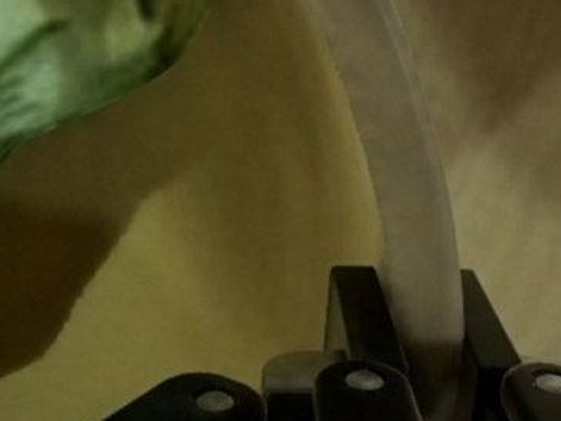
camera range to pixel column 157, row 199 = 263 mm.
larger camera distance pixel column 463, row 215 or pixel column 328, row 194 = Pixel column 463, row 215.
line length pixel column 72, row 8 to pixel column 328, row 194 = 61 mm.
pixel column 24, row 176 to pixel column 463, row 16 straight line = 121 mm.
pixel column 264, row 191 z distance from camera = 233 mm.
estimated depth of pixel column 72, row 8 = 183 mm.
